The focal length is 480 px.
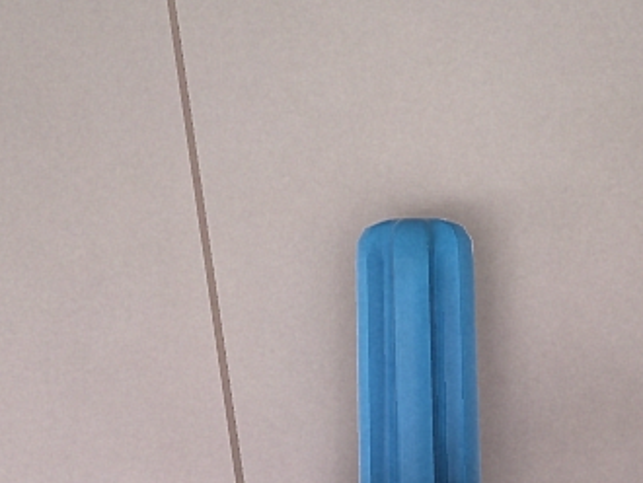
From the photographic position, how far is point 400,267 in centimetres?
9.3

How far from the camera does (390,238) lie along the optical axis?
95 mm

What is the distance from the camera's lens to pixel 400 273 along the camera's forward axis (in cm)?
9.3

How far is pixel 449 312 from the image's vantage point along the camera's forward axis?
3.69 inches

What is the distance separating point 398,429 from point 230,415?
4.6 centimetres

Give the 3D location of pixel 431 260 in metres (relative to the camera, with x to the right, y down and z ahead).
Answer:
(0.022, 0.004, 0.093)

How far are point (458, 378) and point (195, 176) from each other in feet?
0.255

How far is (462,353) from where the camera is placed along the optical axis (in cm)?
9.3

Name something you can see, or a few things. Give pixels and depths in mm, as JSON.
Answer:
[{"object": "blue screwdriver", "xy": [412, 446], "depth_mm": 90}]

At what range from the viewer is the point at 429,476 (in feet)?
0.294

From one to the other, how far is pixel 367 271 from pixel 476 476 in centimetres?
4.5

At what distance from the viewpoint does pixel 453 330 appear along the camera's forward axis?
0.093 m

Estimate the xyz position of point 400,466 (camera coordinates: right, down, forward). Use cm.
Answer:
(1.5, 4.3, 9.1)

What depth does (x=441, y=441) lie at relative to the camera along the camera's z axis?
9.3 cm
